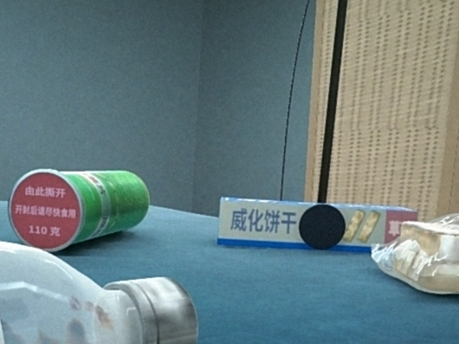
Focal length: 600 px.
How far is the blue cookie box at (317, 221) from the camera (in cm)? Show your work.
True size ≈ 4.9 cm
Edges: (316, 250), (318, 203)
Size in the image = √((318 − 316)² + (250 − 203)²) = 47 px
Depth = focal length × true size / size in the image = 600 × 4.9 / 47 = 62.6 cm
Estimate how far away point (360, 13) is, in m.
1.516
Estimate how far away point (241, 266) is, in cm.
52.1
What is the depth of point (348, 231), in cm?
63.8
